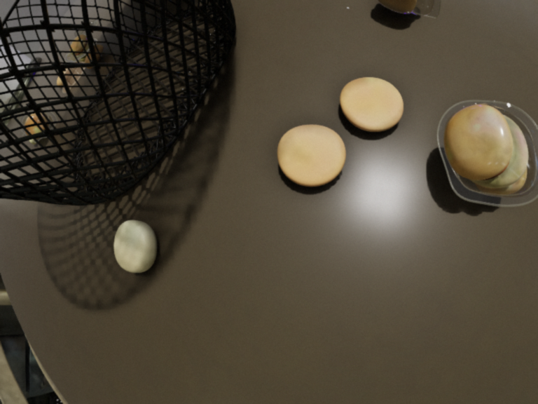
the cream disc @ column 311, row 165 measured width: 2.3 cm.
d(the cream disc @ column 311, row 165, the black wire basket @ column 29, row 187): 9.8 cm.
